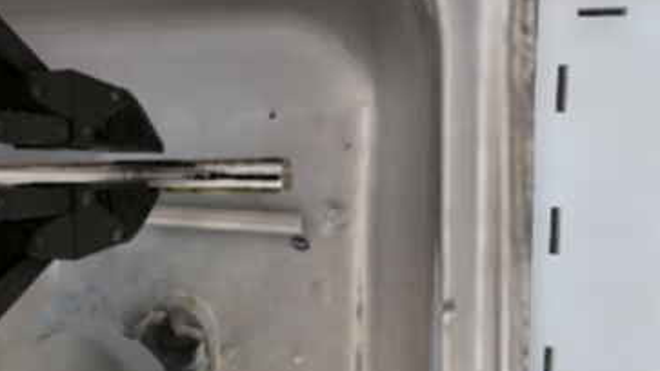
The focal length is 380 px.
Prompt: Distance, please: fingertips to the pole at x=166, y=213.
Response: 4.2in

